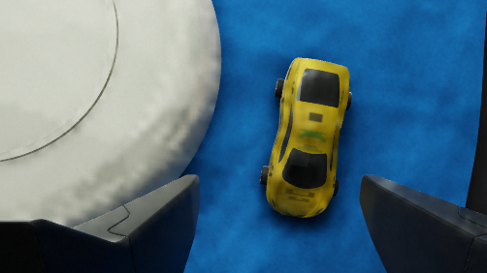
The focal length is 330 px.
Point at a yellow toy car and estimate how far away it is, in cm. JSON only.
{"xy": [305, 193], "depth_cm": 15.7}
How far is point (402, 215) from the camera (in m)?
0.086
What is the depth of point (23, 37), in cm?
14.1
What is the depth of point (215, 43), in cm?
16.4
